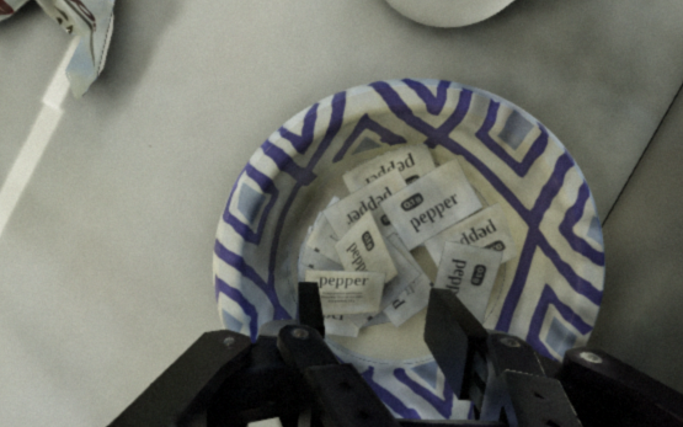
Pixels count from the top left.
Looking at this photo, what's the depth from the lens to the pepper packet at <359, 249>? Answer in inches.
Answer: Approximately 7.8 inches
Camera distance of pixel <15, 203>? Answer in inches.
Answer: Approximately 7.8 inches
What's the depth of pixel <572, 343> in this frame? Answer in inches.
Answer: Approximately 7.2 inches
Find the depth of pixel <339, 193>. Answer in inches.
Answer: Approximately 8.1 inches
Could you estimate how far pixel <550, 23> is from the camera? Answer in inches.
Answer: Approximately 8.1 inches
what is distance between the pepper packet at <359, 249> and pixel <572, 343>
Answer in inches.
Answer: Approximately 3.5 inches
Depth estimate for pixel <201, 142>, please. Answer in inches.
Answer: Approximately 7.9 inches
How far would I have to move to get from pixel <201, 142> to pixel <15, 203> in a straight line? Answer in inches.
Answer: Approximately 3.8 inches
